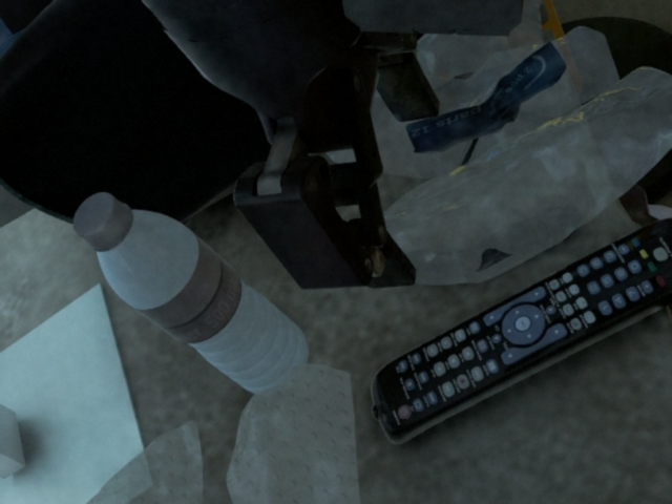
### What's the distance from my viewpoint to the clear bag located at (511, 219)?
589 mm

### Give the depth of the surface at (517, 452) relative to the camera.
546 mm

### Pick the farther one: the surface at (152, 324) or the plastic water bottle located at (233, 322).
The surface at (152, 324)

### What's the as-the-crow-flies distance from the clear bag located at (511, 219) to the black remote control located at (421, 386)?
117 mm

